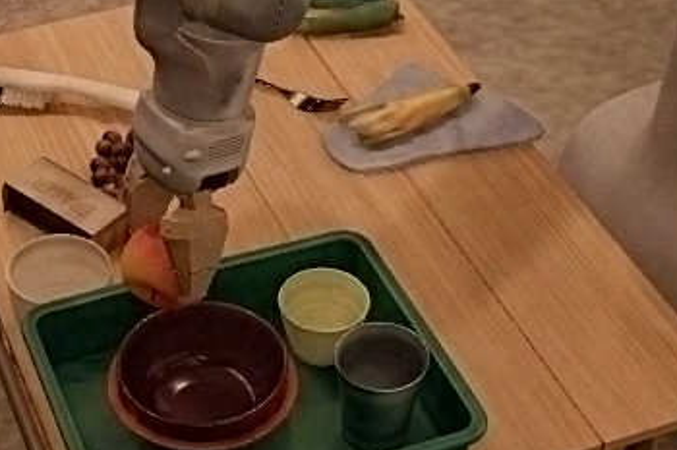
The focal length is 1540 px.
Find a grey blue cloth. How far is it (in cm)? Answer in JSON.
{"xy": [480, 118], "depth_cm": 164.9}
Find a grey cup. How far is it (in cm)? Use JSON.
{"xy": [360, 356], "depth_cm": 132.1}
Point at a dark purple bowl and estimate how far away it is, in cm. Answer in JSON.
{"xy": [233, 381], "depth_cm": 136.6}
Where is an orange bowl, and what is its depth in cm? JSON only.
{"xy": [130, 420], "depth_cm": 129.7}
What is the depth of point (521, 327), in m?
1.436
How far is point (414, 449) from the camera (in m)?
1.238
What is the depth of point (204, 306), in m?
1.361
